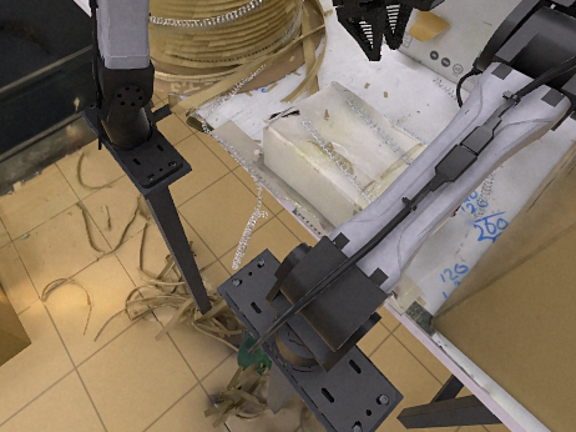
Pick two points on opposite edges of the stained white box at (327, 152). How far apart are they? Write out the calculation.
Physical size ~ 18.0 cm
Endpoints: (296, 191), (368, 103)
Size in pixels = sqrt((368 - 296)**2 + (191 - 103)**2) = 114 px
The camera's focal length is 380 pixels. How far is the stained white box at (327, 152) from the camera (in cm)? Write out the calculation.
Depth = focal length * physical size / size in pixels = 380 * 18.0 / 114 = 60.0 cm
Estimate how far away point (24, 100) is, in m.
1.671
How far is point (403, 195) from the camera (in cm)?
29.9
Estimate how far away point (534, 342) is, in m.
0.368
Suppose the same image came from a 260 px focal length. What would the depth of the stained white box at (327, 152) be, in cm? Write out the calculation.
Depth = focal length * physical size / size in pixels = 260 * 18.0 / 114 = 41.1 cm
